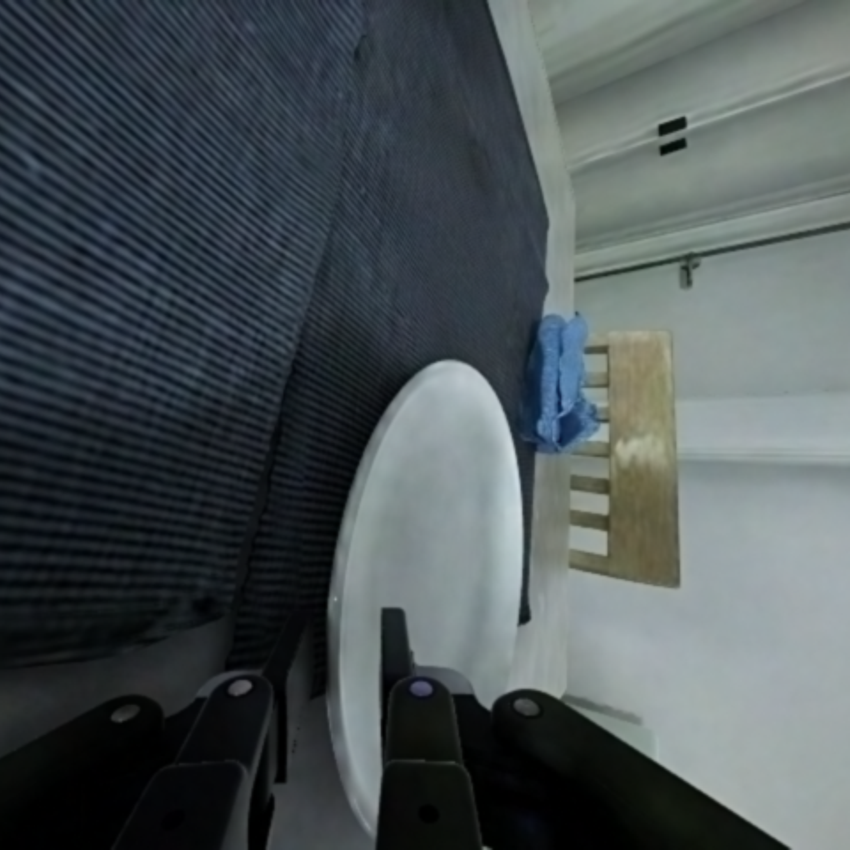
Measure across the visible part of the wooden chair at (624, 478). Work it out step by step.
Actual span ≈ 41.7 cm
Opposite edges: (624, 331), (624, 579)
Span in pixels = 579 − 331 = 248 px
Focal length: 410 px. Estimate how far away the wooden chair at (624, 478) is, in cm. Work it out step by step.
Distance = focal length × actual span ÷ span in pixels = 410 × 41.7 ÷ 248 = 68.9 cm
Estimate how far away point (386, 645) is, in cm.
9.9
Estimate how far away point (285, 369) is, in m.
0.125
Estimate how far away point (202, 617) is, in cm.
9.9
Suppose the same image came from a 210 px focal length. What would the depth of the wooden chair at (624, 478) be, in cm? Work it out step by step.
Distance = focal length × actual span ÷ span in pixels = 210 × 41.7 ÷ 248 = 35.3 cm
